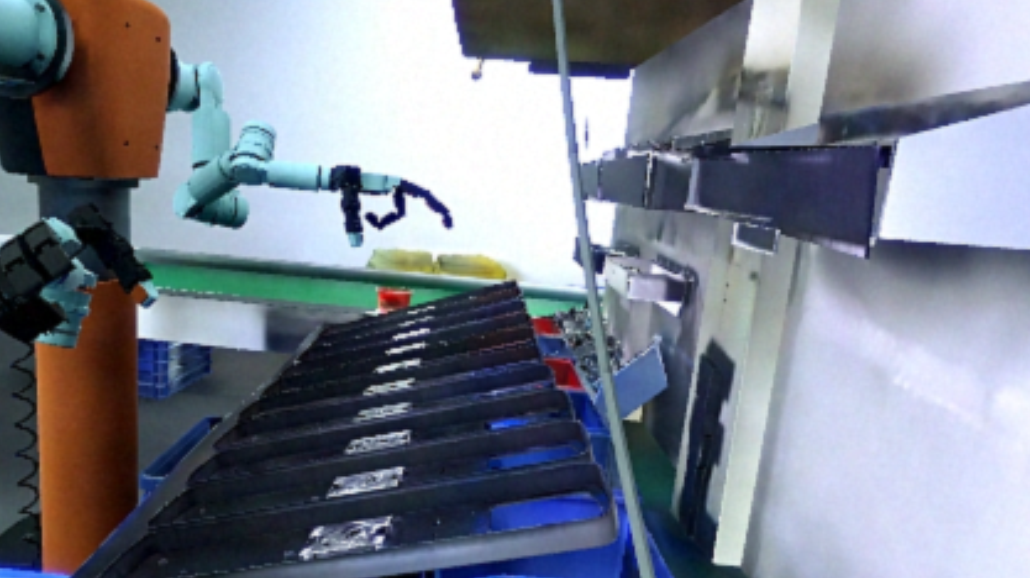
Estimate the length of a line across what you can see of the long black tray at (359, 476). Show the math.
Real size: about 35.5 cm
Edge pixels: (158, 509), (589, 439)
Size in the image = sqrt((589 - 158)^2 + (509 - 439)^2) = 437 px
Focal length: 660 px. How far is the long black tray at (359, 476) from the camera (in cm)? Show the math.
Distance from the camera = focal length * real size / size in the image = 660 * 35.5 / 437 = 53.6 cm
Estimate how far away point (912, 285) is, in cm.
38.5
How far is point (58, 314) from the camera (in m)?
0.676
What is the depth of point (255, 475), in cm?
55.5
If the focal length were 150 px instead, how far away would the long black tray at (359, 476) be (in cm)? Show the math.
Distance from the camera = focal length * real size / size in the image = 150 * 35.5 / 437 = 12.2 cm
